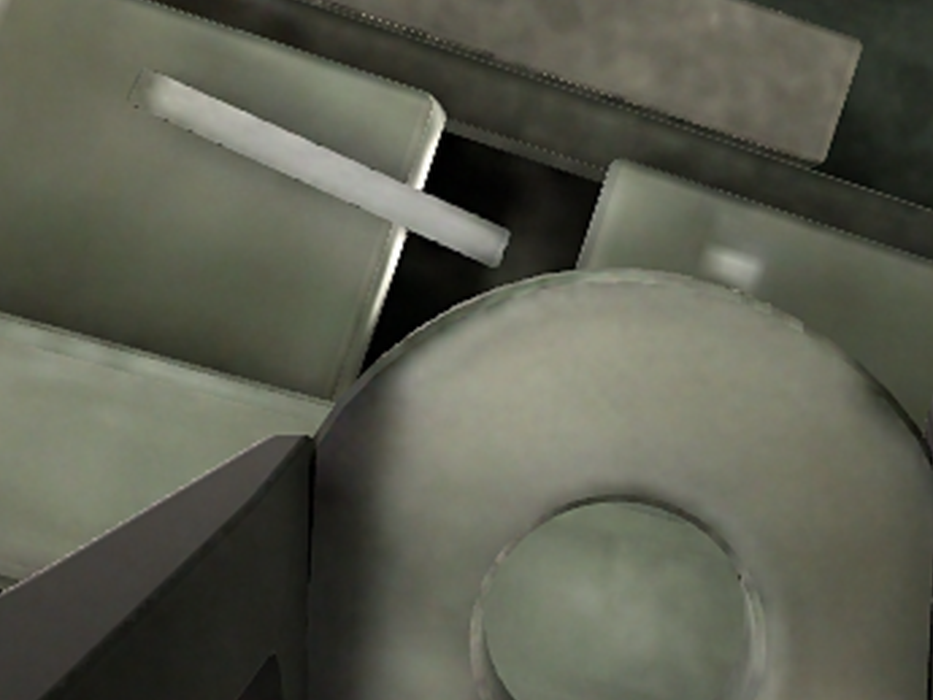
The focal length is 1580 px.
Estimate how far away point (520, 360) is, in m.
0.099
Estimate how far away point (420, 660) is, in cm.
9.9
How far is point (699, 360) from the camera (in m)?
0.099
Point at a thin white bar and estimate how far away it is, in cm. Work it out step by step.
Pixel: (358, 185)
Edges: (132, 83), (505, 250)
Size in the image = √((505 - 132)² + (250 - 83)²) = 409 px
True size ≈ 3.7 cm
Depth = focal length × true size / size in the image = 1580 × 3.7 / 409 = 14.3 cm
